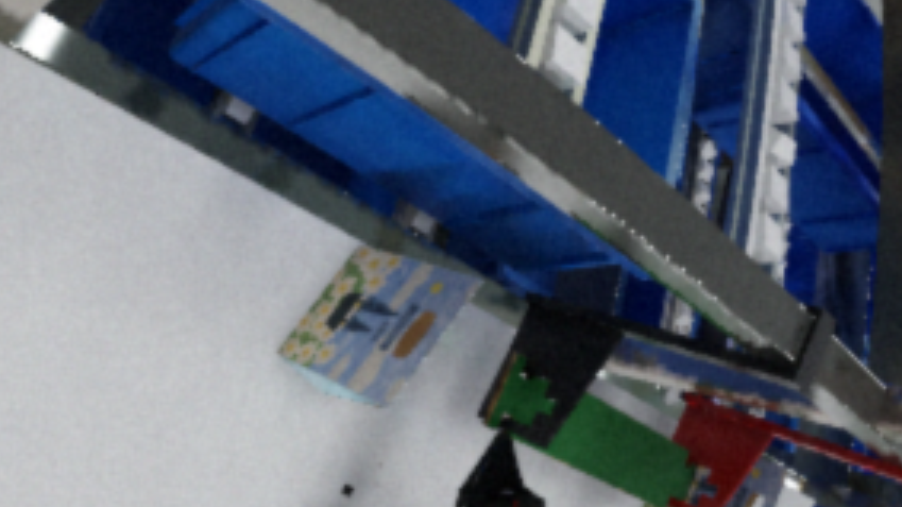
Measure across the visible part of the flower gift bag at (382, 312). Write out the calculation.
Actual size ≈ 14.0 cm
Opposite edges: (323, 392), (421, 261)
Apparent size = √((421 − 323)² + (392 − 261)²) = 164 px
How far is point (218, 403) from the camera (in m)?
0.726
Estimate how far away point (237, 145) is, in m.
0.770
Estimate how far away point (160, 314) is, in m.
0.687
